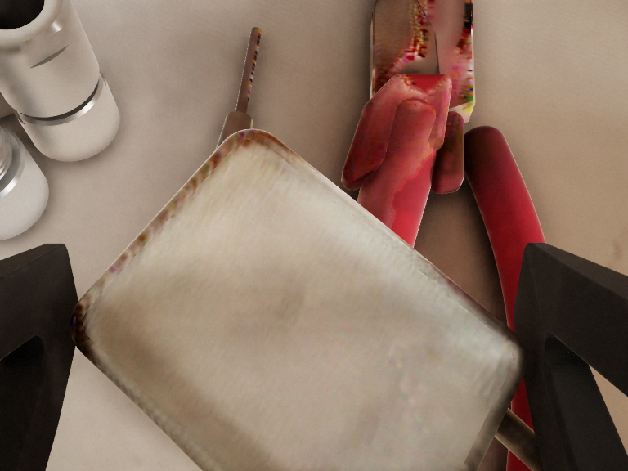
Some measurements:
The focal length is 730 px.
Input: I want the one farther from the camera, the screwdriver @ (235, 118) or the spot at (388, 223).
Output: The screwdriver @ (235, 118).
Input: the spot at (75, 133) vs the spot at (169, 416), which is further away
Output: The spot at (75, 133).
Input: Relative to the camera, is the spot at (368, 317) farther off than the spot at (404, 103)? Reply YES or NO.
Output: NO.
